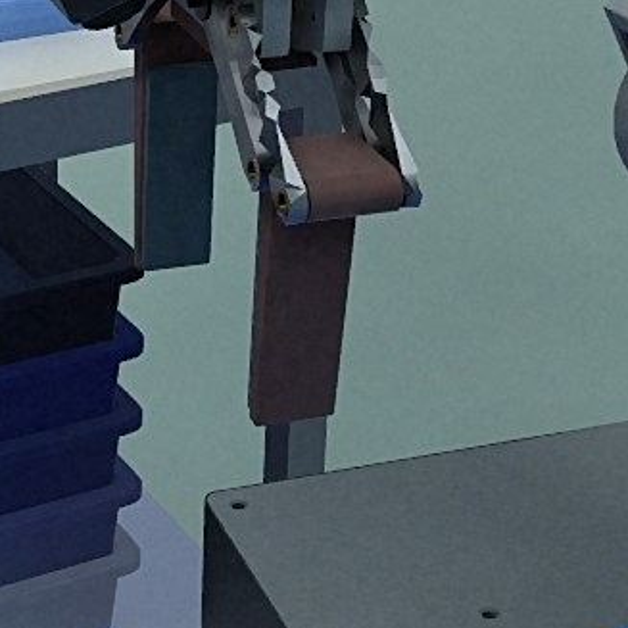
[request] Which is closer to the camera if you compare the point at (39, 588) and the point at (371, 536)?
[reply] the point at (371, 536)
[request] State how much farther from the camera the point at (292, 555) is than the point at (250, 386).
[reply] 0.86 m
[request] What's the 3D distance the point at (496, 531) to the point at (250, 386)?
[reply] 0.92 m
[request] Report the depth value at the point at (70, 296).
[reply] 1.50 m
